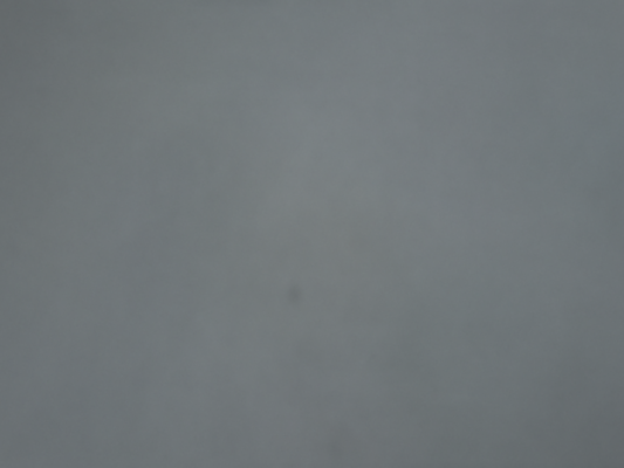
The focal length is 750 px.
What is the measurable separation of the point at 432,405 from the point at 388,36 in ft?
0.332

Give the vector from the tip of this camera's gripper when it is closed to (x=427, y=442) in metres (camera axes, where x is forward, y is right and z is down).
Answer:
(0.083, 0.023, 0.053)

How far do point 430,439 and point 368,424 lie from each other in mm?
15

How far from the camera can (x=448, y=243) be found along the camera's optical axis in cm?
18.8

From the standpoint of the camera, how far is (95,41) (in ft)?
0.774

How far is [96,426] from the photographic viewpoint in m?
0.201

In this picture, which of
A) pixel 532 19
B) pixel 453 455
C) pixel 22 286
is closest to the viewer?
pixel 453 455

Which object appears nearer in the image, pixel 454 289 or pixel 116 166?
pixel 454 289

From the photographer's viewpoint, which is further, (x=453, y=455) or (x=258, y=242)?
(x=258, y=242)

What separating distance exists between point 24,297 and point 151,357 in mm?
46

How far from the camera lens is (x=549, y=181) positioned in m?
0.185

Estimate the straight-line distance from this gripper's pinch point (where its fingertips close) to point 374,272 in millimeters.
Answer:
99

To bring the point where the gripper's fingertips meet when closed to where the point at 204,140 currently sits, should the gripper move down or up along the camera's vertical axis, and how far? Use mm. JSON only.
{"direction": "up", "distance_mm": 24}

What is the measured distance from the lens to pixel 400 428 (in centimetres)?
17.9

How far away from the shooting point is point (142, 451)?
19.6 cm

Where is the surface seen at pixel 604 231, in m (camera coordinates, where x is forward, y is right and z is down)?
(0.178, 0.071, -0.001)

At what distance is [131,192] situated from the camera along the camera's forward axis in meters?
0.218

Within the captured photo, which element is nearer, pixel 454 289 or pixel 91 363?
pixel 454 289

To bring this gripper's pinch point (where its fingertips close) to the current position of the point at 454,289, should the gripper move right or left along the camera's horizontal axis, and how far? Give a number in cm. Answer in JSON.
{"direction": "right", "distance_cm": 3.1}

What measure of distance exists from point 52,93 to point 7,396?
0.093m

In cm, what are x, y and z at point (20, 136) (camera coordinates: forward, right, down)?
(23.4, -9.1, -3.0)

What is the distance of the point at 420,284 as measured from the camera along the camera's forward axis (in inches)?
7.36

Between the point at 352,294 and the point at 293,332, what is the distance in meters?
0.018

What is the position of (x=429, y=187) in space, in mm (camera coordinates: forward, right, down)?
(193, 30, -12)

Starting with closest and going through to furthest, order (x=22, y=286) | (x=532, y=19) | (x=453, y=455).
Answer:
1. (x=453, y=455)
2. (x=532, y=19)
3. (x=22, y=286)

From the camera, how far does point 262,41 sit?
0.718 ft

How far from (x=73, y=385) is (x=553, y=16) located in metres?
0.164
